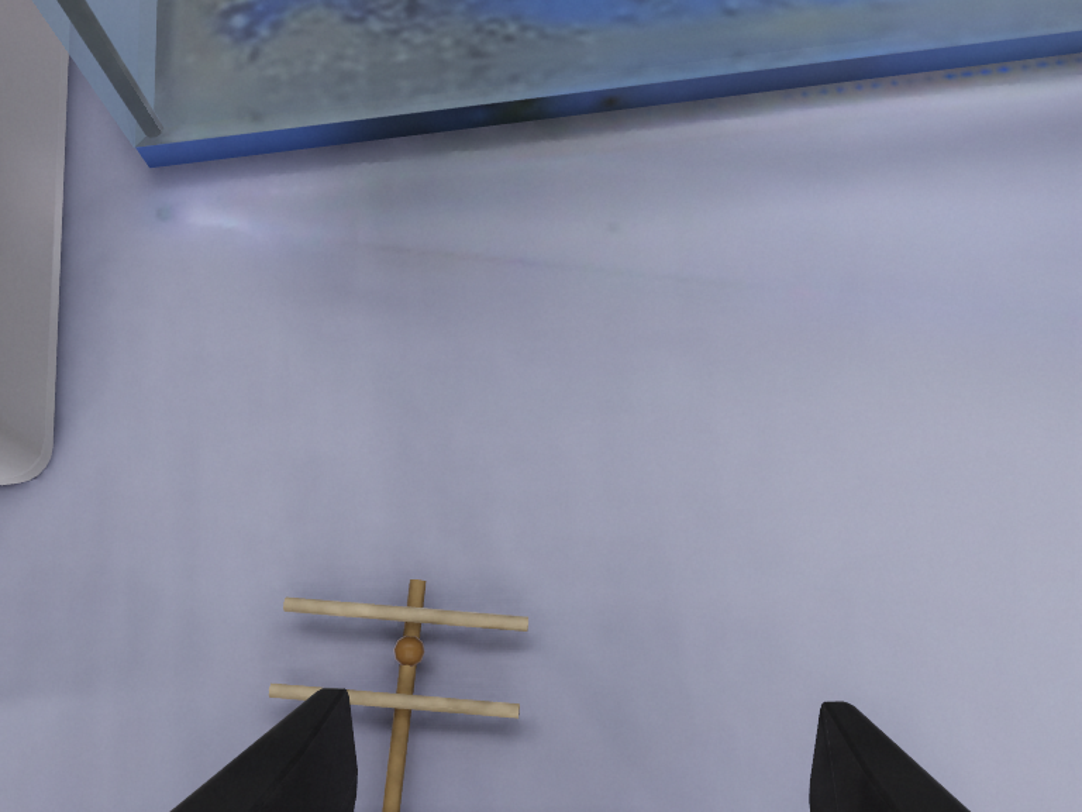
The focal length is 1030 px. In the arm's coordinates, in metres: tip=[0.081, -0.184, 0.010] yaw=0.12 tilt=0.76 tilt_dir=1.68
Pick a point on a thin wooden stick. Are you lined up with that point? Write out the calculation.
Thin wooden stick: at (506, 708)
Where the gripper would land, going straight down: (581, 736)
Gap right in the image ≈ -0.012 m
Gap up in the image ≈ 0.003 m
Image right, in the arm's axes = (cos(yaw), sin(yaw)) = (cos(0.12), sin(0.12)) = (0.993, 0.120)
Image up, in the arm's axes = (-sin(yaw), cos(yaw)) = (-0.120, 0.993)
Move = gap right × image right + gap up × image up = -0.012 × (0.993, 0.120) + 0.003 × (-0.120, 0.993) = (-0.012, 0.002) m
Target = tip + move = (0.081, -0.184) + (-0.012, 0.002) = (0.069, -0.182) m
Length of the move = √((-0.012)² + 0.002²) = 0.012 m
Lined up (within 0.02 m)? 0.012 < 0.02, so yes
